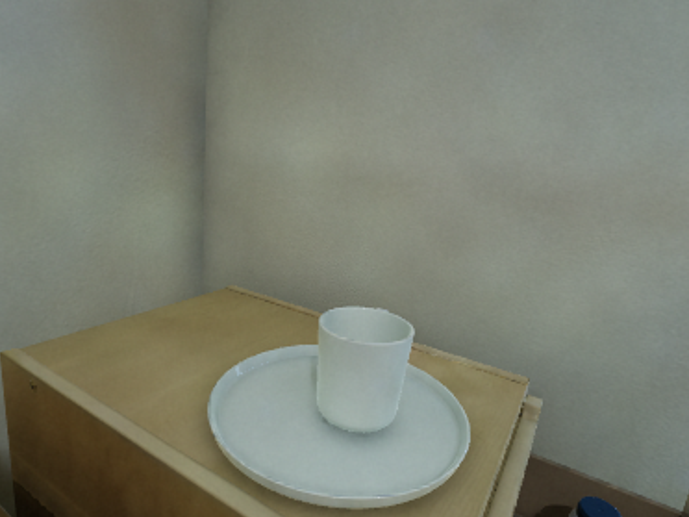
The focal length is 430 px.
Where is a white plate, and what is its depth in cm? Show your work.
Location: (284, 443)
Edge pixels: (207, 402), (464, 455)
Size in the image = √((464 - 207)² + (455 - 402)²) = 262 px
Actual size ≈ 25.3 cm
Distance = focal length · actual size / size in the image = 430 · 25.3 / 262 = 41.5 cm
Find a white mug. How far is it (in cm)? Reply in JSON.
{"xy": [356, 364], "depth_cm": 38.4}
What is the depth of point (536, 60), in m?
0.605
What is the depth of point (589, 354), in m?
0.624
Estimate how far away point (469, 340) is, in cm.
71.5
